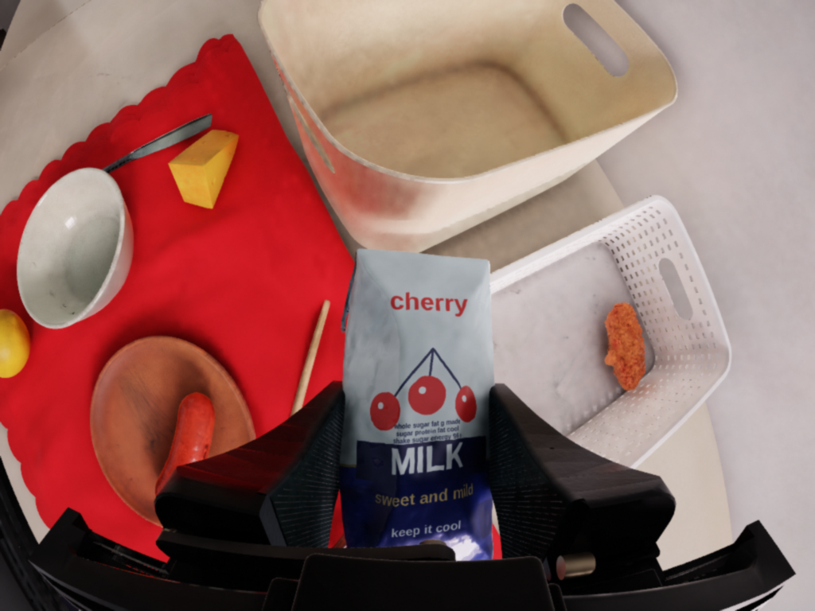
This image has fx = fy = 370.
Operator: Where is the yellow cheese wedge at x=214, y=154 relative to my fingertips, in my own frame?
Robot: Shift 0.150 m left, 0.100 m up and 0.151 m forward.
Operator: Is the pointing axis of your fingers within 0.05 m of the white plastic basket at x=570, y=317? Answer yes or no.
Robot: No
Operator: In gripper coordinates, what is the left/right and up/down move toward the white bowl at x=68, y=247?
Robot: The in-plane displacement from the gripper axis to the white bowl at x=68, y=247 amounts to 0.311 m left and 0.045 m up.
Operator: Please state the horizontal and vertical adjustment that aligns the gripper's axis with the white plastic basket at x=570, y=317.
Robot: To line the gripper up with the white plastic basket at x=570, y=317 in its own frame, it should move 0.125 m right and 0.032 m down.
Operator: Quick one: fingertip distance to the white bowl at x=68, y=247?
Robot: 0.338 m, roughly.
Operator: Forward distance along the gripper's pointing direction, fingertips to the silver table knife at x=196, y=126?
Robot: 0.197 m in the pointing direction.
